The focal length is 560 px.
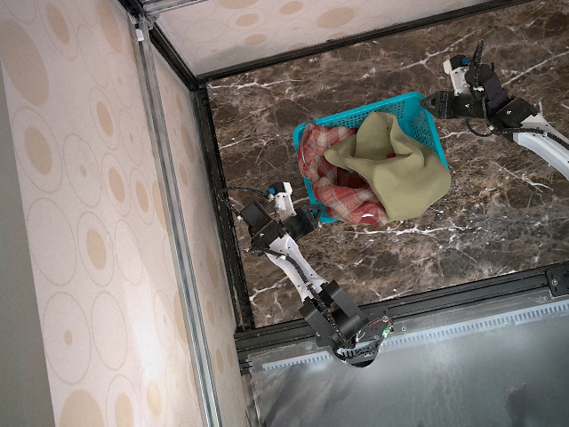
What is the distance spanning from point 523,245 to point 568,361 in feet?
1.001

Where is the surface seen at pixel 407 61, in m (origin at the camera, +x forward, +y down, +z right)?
(1.554, -0.418, 0.340)

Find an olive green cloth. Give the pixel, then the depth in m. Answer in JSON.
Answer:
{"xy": [406, 180], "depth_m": 1.362}

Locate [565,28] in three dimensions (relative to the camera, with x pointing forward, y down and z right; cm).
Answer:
(152.1, -50.1, 76.0)

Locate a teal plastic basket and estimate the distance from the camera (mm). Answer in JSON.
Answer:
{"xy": [412, 108], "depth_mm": 1473}

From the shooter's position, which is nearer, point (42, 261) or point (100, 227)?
point (42, 261)

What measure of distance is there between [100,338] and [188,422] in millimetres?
339

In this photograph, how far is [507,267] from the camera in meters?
1.452

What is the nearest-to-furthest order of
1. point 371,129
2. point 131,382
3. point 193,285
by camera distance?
point 131,382 → point 193,285 → point 371,129

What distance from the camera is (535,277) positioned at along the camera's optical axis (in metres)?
1.440

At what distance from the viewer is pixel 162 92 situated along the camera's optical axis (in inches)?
52.95

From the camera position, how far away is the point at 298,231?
132.7 centimetres

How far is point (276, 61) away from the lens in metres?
1.614

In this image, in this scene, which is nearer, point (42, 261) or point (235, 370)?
point (42, 261)

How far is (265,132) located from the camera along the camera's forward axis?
156.9 centimetres

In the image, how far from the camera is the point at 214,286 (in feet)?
4.634

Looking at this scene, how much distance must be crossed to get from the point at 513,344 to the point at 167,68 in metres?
1.131

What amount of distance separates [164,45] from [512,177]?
3.116ft

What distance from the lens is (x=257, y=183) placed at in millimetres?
1552
